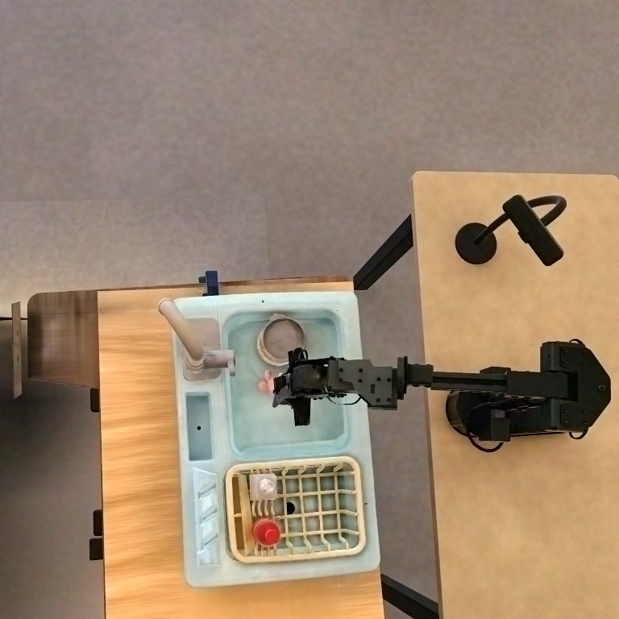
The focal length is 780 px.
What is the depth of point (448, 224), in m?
1.313
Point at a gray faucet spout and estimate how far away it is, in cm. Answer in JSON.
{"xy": [198, 350], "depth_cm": 94.3}
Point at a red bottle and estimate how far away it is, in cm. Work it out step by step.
Position in the image: (268, 532)
Edges: (257, 541), (275, 522)
Apparent size = √((275 - 257)² + (541 - 522)²) = 26 px
Actual size ≈ 3.4 cm
Depth = focal length · actual size / apparent size = 780 · 3.4 / 26 = 102.0 cm
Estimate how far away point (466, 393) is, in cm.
118.3
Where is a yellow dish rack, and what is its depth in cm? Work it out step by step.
Position in the image: (241, 501)
Edges: (227, 515), (362, 504)
Apparent size = √((362 - 227)² + (515 - 504)²) = 135 px
Actual size ≈ 18.6 cm
Depth = focal length · actual size / apparent size = 780 · 18.6 / 135 = 107.5 cm
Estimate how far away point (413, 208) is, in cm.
131.8
